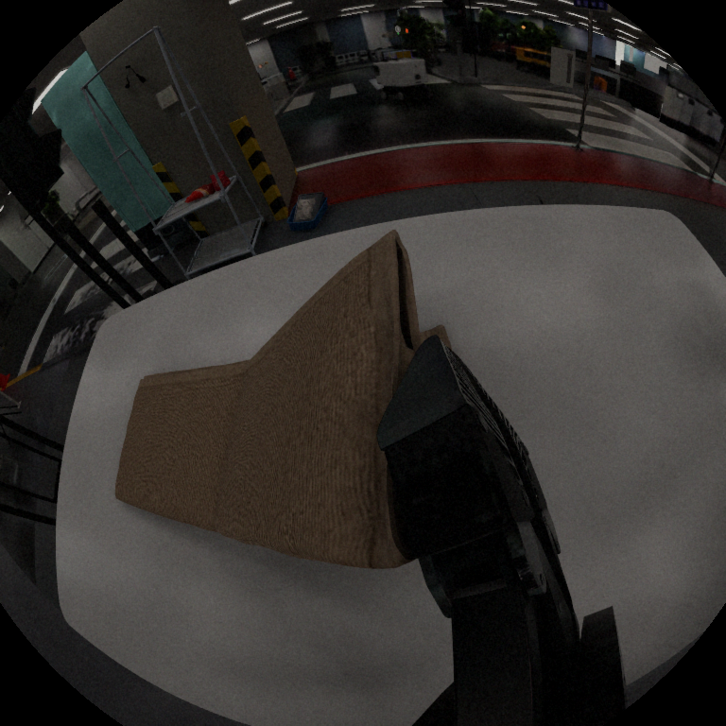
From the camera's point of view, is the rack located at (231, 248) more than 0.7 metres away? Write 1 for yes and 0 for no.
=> 1
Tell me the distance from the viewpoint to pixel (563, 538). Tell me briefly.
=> 0.171 metres.
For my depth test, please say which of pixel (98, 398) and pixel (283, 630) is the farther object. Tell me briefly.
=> pixel (98, 398)
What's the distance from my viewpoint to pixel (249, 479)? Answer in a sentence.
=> Its depth is about 0.166 metres.
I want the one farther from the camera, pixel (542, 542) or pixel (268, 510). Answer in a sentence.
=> Pixel (268, 510) is the farther one.
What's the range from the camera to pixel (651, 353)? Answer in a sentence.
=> The camera is 0.217 metres from pixel (651, 353).
